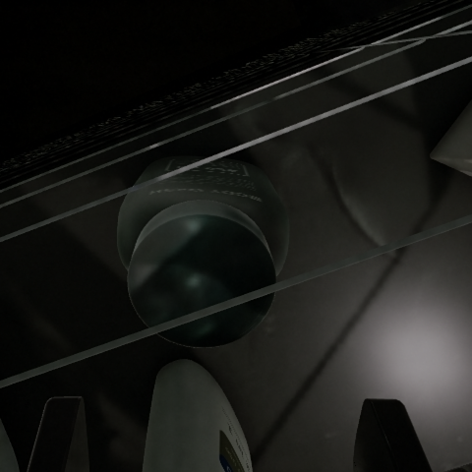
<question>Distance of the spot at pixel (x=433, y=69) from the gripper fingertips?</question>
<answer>Around 8.2 inches.</answer>
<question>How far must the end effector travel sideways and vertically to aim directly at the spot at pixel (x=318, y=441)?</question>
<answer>Right by 2.3 inches and down by 5.5 inches.</answer>
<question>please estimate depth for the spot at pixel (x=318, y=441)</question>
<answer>Around 12.9 inches.</answer>
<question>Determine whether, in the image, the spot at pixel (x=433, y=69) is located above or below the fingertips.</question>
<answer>Above.</answer>
